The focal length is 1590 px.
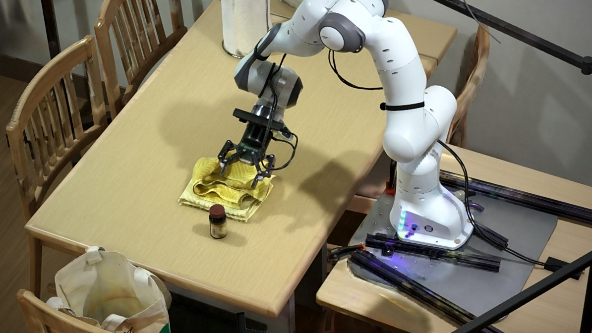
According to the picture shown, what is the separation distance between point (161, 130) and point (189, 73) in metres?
0.264

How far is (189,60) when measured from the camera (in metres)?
4.823

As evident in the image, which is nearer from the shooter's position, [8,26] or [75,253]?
[75,253]

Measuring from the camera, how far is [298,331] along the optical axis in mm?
5027

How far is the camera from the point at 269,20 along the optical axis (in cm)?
479.2

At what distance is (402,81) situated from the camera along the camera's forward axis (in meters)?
3.890

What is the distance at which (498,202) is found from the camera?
4.321 meters

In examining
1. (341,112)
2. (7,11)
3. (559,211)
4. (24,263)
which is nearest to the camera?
(559,211)

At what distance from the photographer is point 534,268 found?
415.3 cm

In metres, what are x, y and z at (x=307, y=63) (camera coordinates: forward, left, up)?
(4.802, -0.034, 0.313)

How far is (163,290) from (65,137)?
2.725 feet

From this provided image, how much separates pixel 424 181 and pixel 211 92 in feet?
2.944

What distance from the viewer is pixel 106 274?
13.986 ft

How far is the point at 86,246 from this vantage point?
13.942 ft

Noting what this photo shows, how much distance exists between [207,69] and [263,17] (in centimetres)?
23.2

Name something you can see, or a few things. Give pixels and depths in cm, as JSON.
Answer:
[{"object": "dark brown bottle", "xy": [221, 225], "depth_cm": 422.3}, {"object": "chair", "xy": [112, 8], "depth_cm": 489.8}]

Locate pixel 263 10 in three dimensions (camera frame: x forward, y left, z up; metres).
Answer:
(4.735, 0.098, 0.465)

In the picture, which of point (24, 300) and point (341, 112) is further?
point (341, 112)
